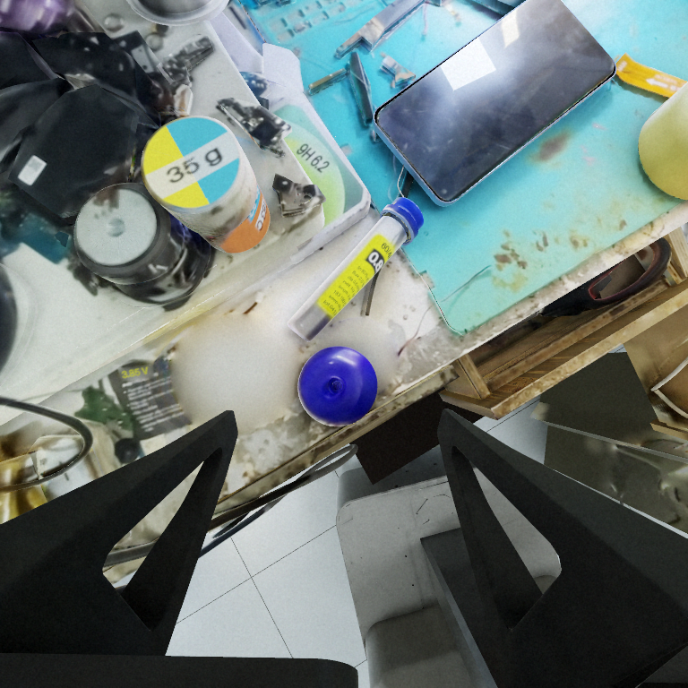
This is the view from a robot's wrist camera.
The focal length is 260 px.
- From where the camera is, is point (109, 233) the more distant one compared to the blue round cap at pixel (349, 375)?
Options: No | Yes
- No
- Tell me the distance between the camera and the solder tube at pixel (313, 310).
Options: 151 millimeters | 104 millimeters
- 151 millimeters
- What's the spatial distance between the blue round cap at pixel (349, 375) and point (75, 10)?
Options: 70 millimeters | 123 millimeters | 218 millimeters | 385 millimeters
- 218 millimeters
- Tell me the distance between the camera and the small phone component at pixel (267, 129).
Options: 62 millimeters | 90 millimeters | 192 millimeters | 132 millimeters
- 132 millimeters
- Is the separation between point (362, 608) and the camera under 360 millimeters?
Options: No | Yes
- No
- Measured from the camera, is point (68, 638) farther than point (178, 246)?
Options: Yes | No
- No
